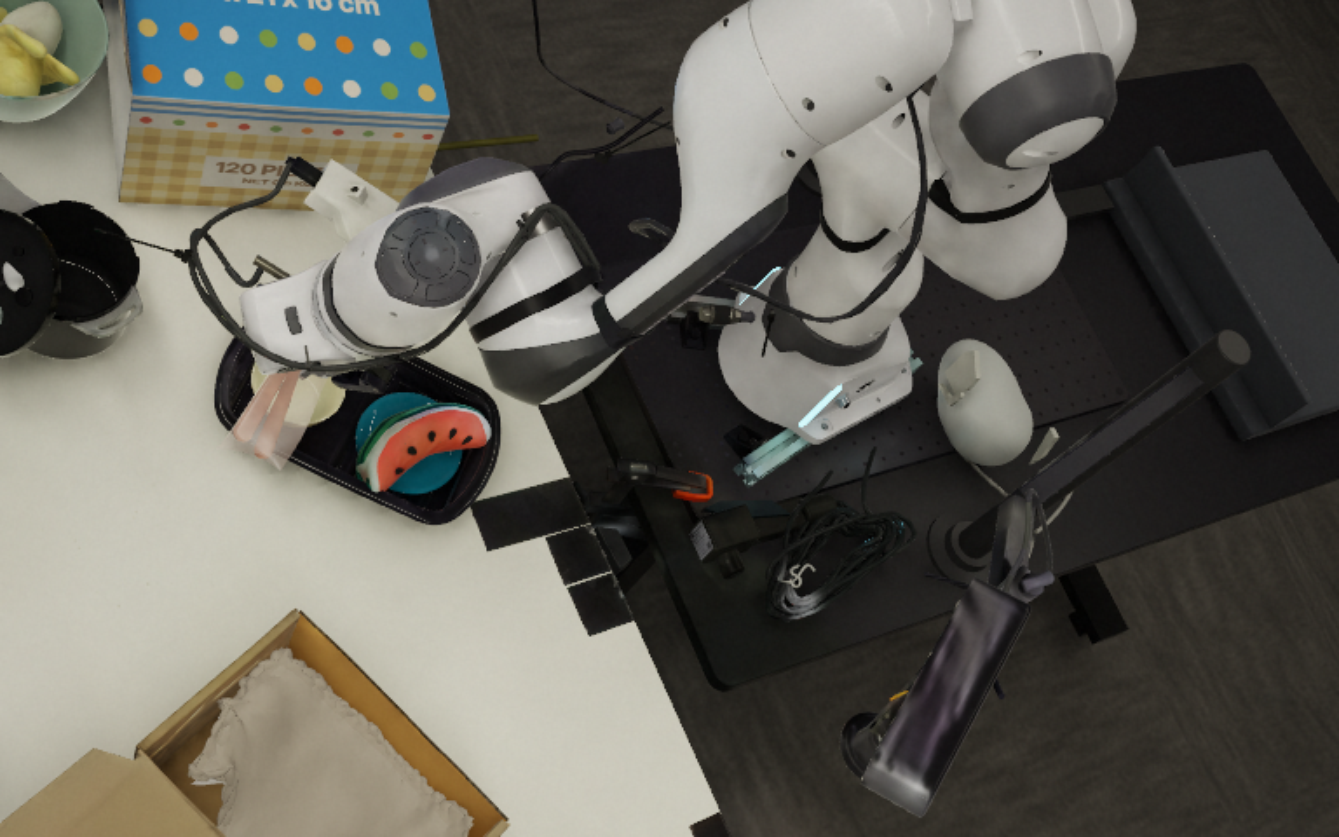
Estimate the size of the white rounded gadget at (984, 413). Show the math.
Real span ≈ 13.9 cm
Opposite edges: (950, 345), (1009, 462)
Span in the image = √((1009 - 950)² + (462 - 345)²) = 131 px
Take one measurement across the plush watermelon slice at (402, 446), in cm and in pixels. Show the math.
Real span ≈ 12.4 cm
Opposite edges: (355, 468), (479, 411)
Span in the image = √((479 - 355)² + (468 - 411)²) = 136 px
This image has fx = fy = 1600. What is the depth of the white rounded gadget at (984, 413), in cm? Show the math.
Depth = focal length × real span / span in the image = 1600 × 13.9 / 131 = 169.8 cm
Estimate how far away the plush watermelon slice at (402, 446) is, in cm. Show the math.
Depth = focal length × real span / span in the image = 1600 × 12.4 / 136 = 145.9 cm
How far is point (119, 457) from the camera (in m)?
1.37
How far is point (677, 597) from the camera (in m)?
1.56
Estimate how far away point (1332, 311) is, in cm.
207.0
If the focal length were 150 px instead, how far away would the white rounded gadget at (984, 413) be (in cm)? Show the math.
Depth = focal length × real span / span in the image = 150 × 13.9 / 131 = 15.9 cm
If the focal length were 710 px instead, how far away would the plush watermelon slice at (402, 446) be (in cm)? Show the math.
Depth = focal length × real span / span in the image = 710 × 12.4 / 136 = 64.7 cm
